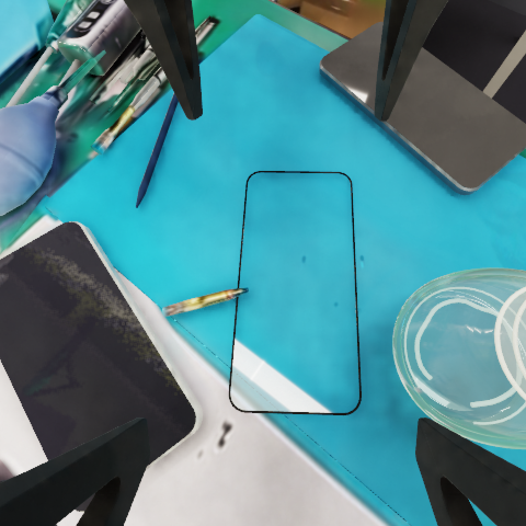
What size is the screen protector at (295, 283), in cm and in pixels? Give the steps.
Actual span ≈ 14.8 cm
Endpoints: (295, 170), (295, 413)
Span in pixels = 413 - 170 = 243 px
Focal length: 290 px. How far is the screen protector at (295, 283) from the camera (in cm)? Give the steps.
Depth = focal length * actual span / span in pixels = 290 * 14.8 / 243 = 17.7 cm
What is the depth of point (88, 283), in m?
0.17
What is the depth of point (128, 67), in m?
0.23
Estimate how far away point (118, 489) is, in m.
0.07
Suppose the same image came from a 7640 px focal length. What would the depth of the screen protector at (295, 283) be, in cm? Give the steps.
Depth = focal length * actual span / span in pixels = 7640 * 14.8 / 243 = 465.3 cm
